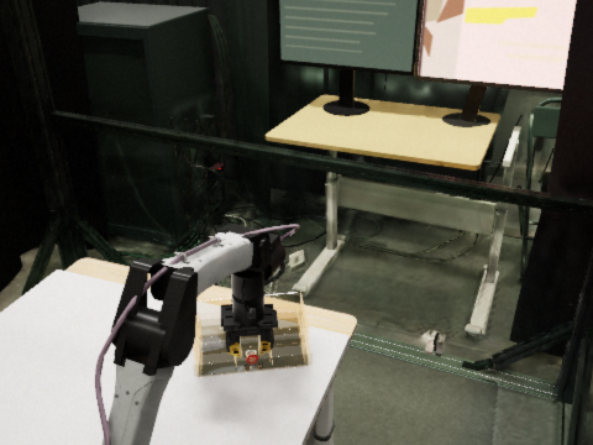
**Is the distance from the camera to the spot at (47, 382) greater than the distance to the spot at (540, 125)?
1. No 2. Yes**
1. No

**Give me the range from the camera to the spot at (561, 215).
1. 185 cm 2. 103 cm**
1. 185 cm

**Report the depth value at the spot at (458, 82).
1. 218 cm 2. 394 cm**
1. 218 cm

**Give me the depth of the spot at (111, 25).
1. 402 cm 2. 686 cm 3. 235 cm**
3. 235 cm

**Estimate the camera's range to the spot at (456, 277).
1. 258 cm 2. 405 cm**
1. 258 cm

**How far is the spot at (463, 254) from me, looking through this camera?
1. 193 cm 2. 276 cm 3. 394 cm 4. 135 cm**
2. 276 cm

